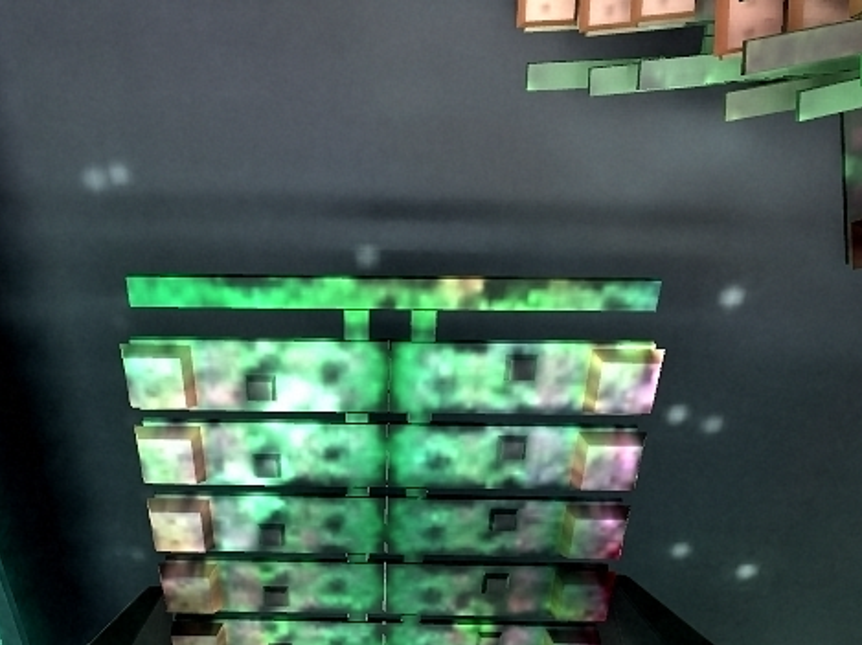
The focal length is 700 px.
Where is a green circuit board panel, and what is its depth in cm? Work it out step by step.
Pixel: (157, 383)
Endpoints: (141, 467), (639, 467)
Size in pixels = 639 - 141 = 498 px
Actual size ≈ 6.4 cm
Depth = focal length · actual size / size in pixels = 700 · 6.4 / 498 = 9.0 cm
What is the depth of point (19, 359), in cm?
13.0
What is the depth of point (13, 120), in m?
0.111
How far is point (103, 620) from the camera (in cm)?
16.0
